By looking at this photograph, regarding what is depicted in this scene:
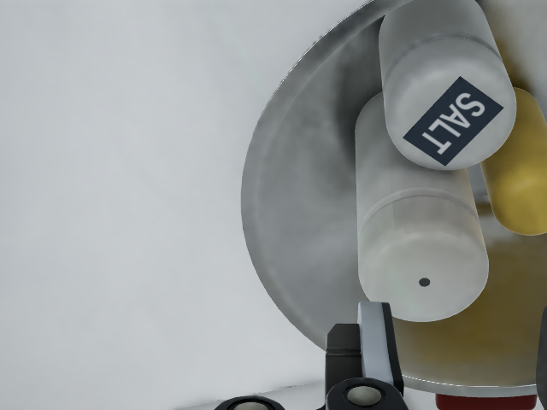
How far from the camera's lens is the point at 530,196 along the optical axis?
22.6 cm

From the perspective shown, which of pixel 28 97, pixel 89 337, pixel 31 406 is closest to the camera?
pixel 28 97

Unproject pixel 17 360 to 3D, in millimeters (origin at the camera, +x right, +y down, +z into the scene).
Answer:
(-126, 76, 380)

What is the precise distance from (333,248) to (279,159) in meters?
0.052

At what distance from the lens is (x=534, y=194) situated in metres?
0.225

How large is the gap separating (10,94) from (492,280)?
193mm

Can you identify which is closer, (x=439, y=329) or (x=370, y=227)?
(x=370, y=227)

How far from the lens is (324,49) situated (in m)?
0.187

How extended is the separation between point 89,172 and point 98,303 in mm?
73

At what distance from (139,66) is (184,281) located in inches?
4.12

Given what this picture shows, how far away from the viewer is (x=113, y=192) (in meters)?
0.315

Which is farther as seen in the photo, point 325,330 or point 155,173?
point 155,173

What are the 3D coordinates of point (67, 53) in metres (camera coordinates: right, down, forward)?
(-0.075, -0.055, 0.279)

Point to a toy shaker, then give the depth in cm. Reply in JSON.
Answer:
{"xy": [459, 109], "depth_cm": 21.0}

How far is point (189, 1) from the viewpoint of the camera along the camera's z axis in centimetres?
26.4

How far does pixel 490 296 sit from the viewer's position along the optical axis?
0.275 m

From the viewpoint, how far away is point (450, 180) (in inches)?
8.87

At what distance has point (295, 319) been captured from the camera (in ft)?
0.794
